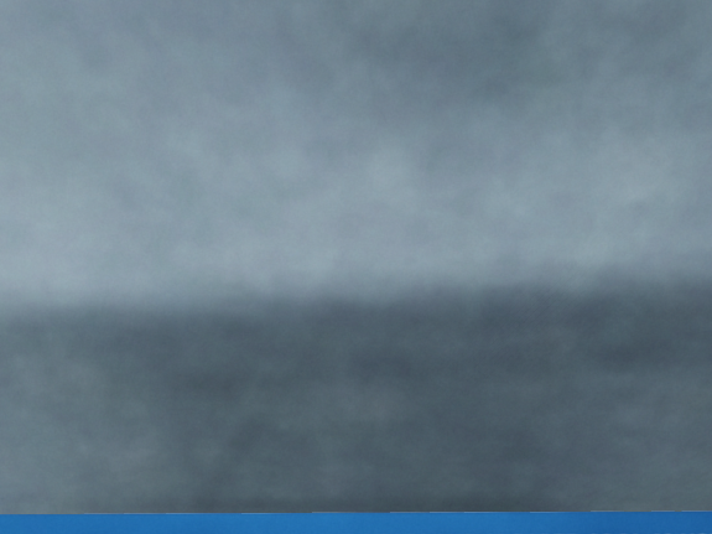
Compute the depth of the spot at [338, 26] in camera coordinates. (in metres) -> About 0.169 m.
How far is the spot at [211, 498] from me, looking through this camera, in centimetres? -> About 24.5 cm.
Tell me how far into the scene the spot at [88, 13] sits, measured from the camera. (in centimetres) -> About 16.8 cm.
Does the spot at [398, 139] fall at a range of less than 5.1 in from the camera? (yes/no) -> No.
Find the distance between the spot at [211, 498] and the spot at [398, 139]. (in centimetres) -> About 12.4 cm.
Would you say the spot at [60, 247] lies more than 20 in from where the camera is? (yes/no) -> No.
